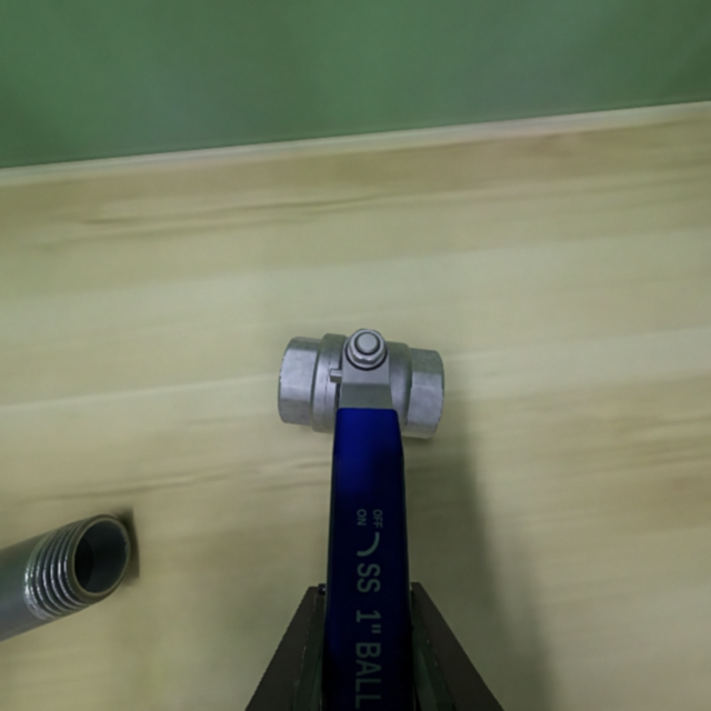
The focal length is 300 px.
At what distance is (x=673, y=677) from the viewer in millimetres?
121

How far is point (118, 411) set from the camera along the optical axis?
0.150 m

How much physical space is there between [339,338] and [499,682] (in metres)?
0.154

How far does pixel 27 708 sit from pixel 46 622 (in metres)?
0.051

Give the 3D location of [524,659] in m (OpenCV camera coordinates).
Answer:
(0.070, 0.125, 0.123)

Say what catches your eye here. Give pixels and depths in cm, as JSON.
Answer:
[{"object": "silver metal pipe", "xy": [41, 572], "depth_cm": 10.4}, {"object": "silver ball valve", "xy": [338, 376], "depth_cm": 10.3}]

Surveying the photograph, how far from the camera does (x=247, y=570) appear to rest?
0.131 m

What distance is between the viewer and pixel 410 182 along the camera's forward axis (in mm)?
186

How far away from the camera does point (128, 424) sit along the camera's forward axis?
0.148 metres

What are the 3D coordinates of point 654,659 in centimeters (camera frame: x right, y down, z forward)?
(12.3, 12.5, 12.3)

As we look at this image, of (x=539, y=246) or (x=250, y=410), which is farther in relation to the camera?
(x=539, y=246)

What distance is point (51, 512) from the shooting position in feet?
0.452

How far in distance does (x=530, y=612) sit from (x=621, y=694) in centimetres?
4.2

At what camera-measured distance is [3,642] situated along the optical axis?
0.125 m

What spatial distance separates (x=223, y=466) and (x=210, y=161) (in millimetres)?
185

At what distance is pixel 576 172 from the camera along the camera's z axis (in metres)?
0.187

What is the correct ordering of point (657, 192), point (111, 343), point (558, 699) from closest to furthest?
point (558, 699) → point (111, 343) → point (657, 192)

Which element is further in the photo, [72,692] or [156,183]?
[156,183]
